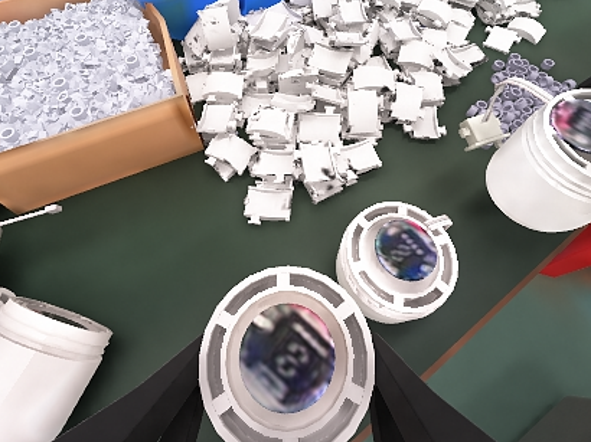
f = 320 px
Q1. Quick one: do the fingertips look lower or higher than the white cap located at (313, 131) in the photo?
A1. lower

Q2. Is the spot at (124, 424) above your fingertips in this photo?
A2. no

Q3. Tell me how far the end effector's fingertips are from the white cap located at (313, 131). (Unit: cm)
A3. 15.6 centimetres

